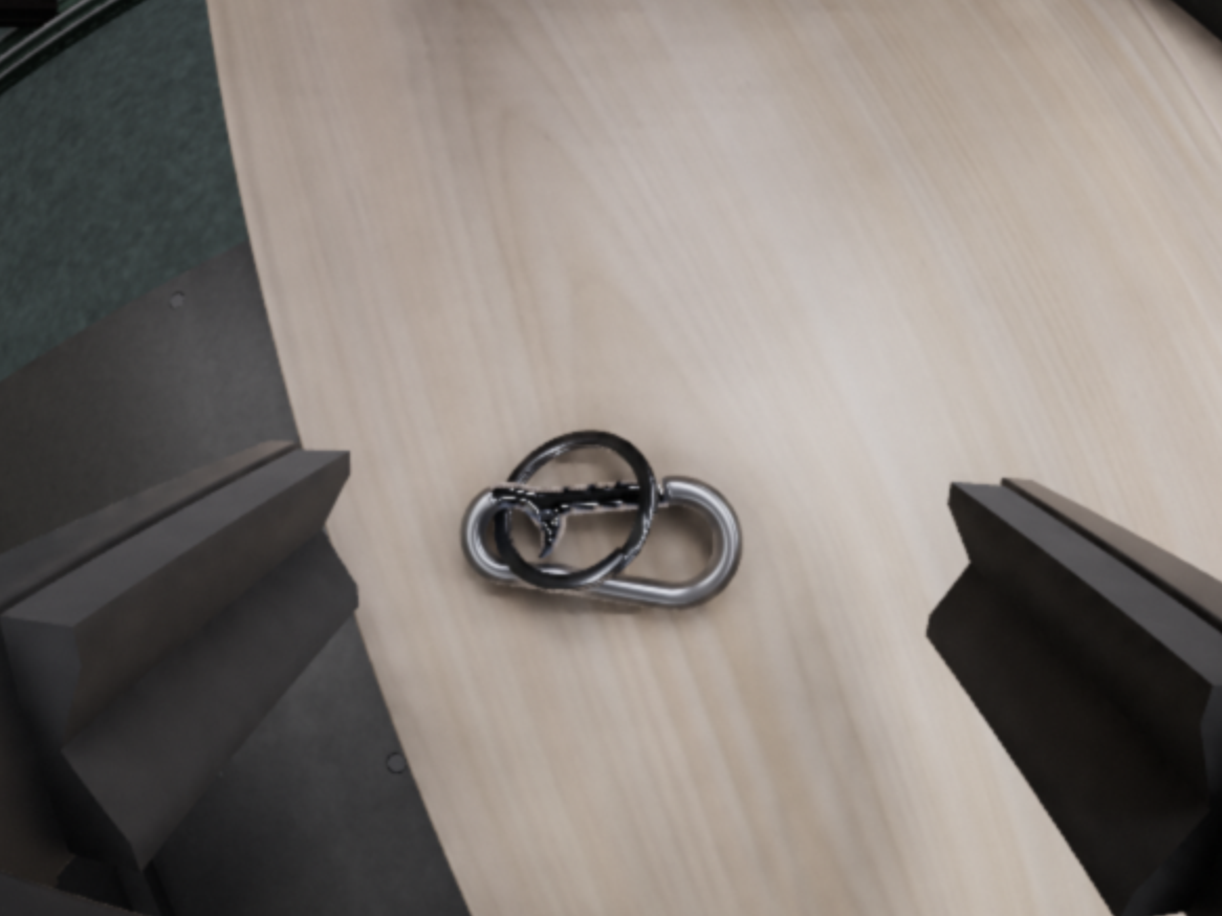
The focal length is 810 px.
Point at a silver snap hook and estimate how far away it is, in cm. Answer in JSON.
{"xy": [592, 579], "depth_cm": 13.0}
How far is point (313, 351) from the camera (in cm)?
15.1
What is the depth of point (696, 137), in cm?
15.5
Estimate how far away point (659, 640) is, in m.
0.14
